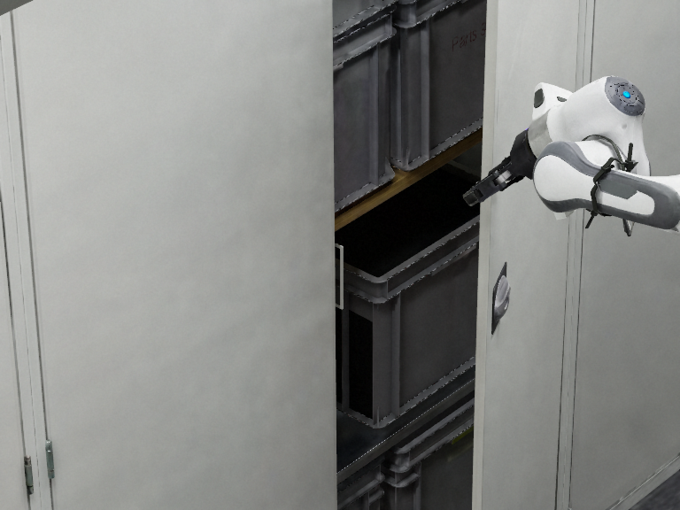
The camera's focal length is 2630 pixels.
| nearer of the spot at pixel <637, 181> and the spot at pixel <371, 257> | The spot at pixel <637, 181> |
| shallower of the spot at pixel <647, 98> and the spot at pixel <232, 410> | The spot at pixel <232, 410> |
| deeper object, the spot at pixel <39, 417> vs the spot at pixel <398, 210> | The spot at pixel <398, 210> |
